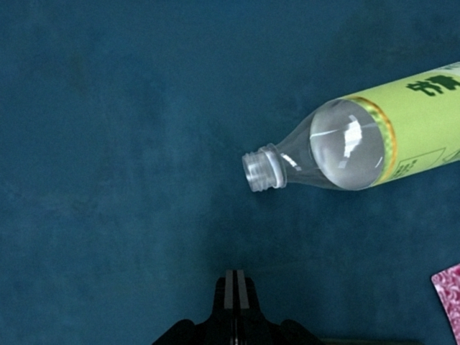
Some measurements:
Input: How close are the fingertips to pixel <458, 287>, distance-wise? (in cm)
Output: I'd put it at 19.7 cm.
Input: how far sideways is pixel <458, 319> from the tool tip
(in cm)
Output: 19.5 cm to the right, more or less.
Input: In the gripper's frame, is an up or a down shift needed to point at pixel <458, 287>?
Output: Move the gripper down.
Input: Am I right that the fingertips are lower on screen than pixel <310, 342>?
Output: No.
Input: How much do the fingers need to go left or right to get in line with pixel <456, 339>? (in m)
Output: It comes to 0.195 m to the right.
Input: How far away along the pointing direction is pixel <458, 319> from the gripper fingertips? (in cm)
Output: Roughly 1.6 cm ahead of the tips.
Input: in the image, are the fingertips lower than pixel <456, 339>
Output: No.
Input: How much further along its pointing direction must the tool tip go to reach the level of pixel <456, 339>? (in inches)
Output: Roughly 0.7 in ahead of the tips.
